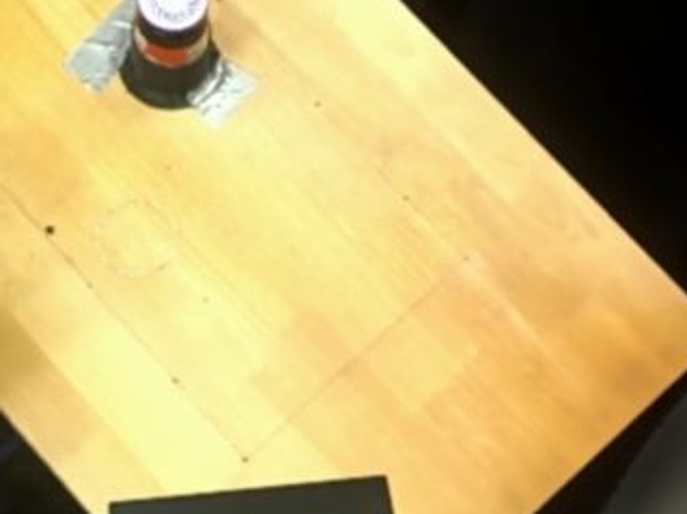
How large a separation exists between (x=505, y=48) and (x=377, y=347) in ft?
2.494

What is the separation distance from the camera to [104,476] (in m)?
1.485

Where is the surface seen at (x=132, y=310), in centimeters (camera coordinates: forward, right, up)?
(154.3, -20.6, -5.3)

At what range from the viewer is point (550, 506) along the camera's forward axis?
2.035 meters

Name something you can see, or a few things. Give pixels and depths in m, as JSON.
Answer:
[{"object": "black jar holder", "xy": [171, 82], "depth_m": 1.588}]

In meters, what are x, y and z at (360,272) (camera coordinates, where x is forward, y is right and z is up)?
(1.585, 0.017, -0.015)

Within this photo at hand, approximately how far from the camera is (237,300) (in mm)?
1559

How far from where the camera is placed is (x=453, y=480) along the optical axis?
5.001 ft

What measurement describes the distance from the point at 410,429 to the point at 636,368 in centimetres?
23.9

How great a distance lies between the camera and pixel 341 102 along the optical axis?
5.397 feet

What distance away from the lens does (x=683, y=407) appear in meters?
1.613

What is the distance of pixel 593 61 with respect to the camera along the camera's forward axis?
6.521 ft

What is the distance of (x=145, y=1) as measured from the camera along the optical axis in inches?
59.25
